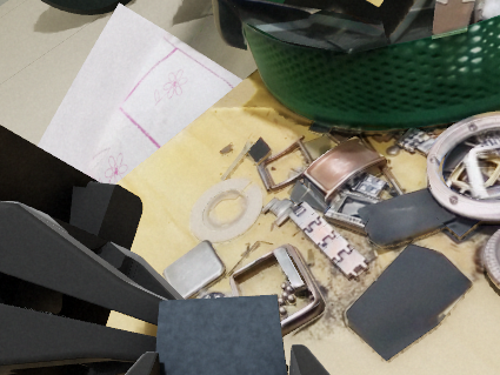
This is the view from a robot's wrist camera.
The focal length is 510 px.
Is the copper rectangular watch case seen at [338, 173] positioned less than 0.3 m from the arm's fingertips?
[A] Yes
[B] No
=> A
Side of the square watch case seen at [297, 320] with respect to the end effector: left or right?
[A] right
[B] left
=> A
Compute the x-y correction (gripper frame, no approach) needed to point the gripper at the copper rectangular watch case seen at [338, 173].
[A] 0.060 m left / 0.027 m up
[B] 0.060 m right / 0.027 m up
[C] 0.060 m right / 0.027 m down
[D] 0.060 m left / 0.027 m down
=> C
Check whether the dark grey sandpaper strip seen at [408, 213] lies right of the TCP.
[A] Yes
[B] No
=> A
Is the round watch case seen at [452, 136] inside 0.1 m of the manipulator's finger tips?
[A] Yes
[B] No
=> B
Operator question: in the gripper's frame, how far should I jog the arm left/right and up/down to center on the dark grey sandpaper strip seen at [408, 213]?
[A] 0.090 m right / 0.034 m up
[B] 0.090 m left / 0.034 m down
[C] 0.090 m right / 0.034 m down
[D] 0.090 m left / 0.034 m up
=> C
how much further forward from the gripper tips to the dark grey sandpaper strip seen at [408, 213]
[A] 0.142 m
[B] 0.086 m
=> A
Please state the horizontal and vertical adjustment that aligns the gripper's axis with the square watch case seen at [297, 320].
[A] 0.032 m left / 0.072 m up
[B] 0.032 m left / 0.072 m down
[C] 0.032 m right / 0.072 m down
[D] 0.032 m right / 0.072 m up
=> C
